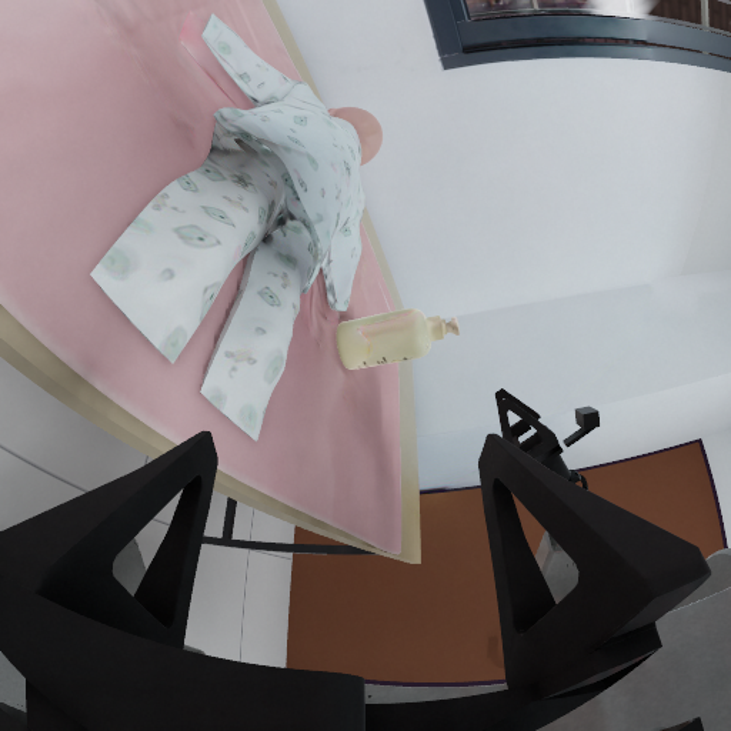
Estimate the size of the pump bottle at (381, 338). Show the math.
Physical span ≈ 12.6 cm
Endpoints: (337, 346), (426, 331)
Span in the image = √((426 - 337)² + (346 - 331)²) = 90 px
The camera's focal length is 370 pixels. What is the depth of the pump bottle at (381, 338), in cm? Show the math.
Depth = focal length · physical span / span in the image = 370 · 12.6 / 90 = 51.8 cm
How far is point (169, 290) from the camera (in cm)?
19.2
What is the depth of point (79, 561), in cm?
4.5
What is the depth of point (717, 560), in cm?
30.3
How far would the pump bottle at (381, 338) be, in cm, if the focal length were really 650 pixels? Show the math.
Depth = focal length · physical span / span in the image = 650 · 12.6 / 90 = 91.0 cm
